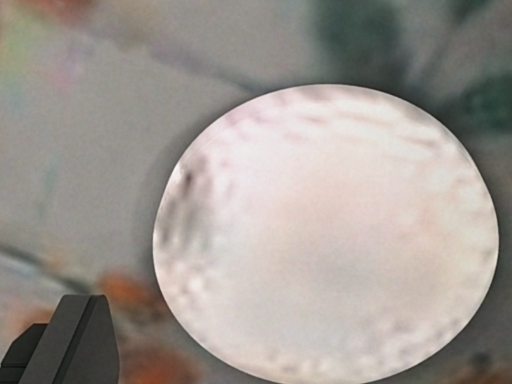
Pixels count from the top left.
left or right of the jaws: the white round lid at (271, 258)
Tell me briefly.
left
Along the gripper's forward direction, how far do the fingertips have left to the white round lid at (271, 258) in millimeters? Tell me briefly.
17 mm along the approach axis.
How much more must the gripper move forward for its fingers to be level with point (235, 285) in millimeters? Tell me briefly.
17 mm more.
if the hand moves 6.9 mm straight ahead, does it still fall short of point (265, 343)
Answer yes or no.
yes
